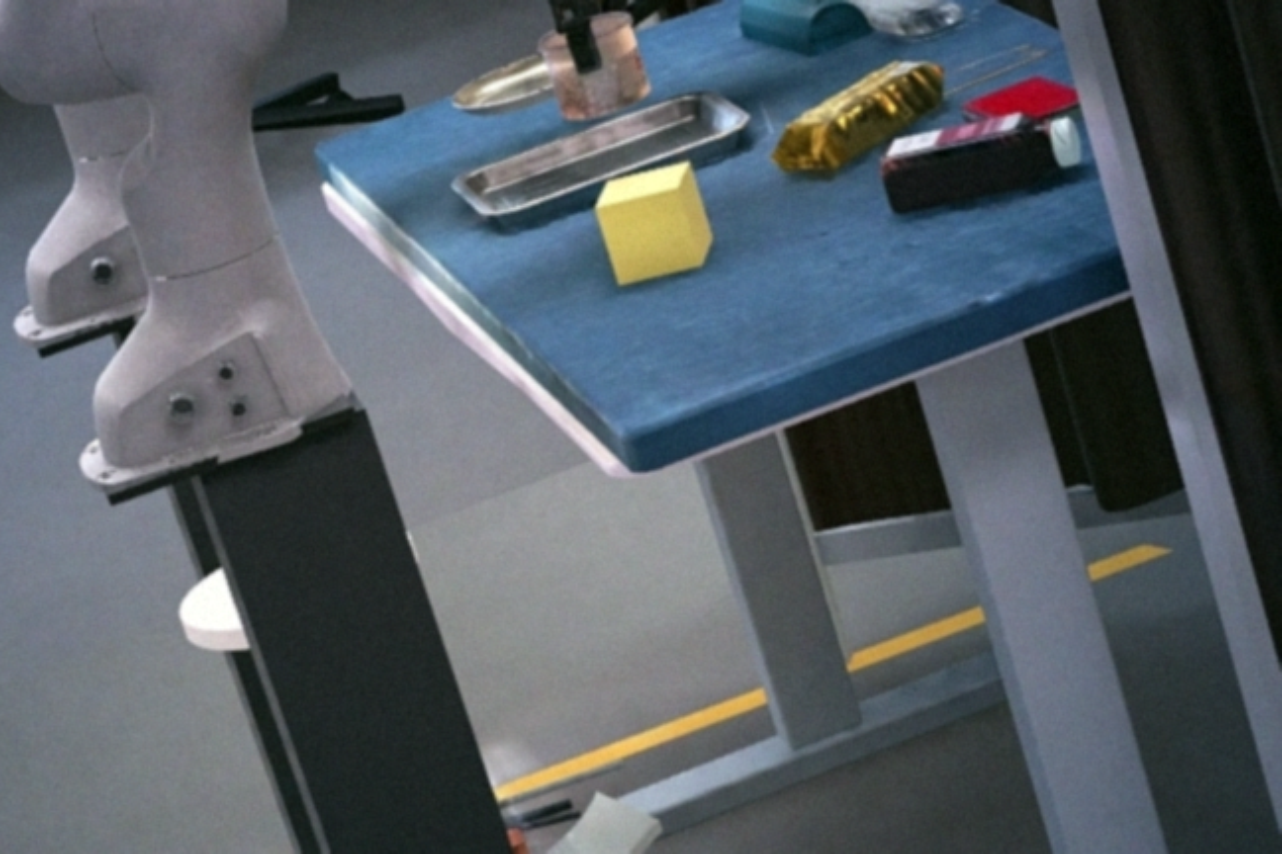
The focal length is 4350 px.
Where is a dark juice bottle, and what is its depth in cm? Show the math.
Location: (964, 172)
Edges: (882, 180), (1052, 144)
Apparent size = sqrt((1052 - 882)^2 + (180 - 144)^2) = 174 px
True size ≈ 13.7 cm
Distance = focal length * true size / apparent size = 4350 * 13.7 / 174 = 342.5 cm
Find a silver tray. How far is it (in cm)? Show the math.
Location: (521, 180)
Edges: (473, 206), (741, 108)
Apparent size = sqrt((741 - 473)^2 + (206 - 108)^2) = 285 px
True size ≈ 25.3 cm
Distance = focal length * true size / apparent size = 4350 * 25.3 / 285 = 386.2 cm
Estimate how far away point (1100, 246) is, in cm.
321.5
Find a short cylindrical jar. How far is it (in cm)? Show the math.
Location: (578, 89)
Edges: (554, 91), (642, 64)
Apparent size = sqrt((642 - 554)^2 + (91 - 64)^2) = 92 px
True size ≈ 7.7 cm
Distance = focal length * true size / apparent size = 4350 * 7.7 / 92 = 364.1 cm
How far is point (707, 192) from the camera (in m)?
3.68
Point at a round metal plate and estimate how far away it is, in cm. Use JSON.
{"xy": [497, 91], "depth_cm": 386.1}
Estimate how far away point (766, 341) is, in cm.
324.5
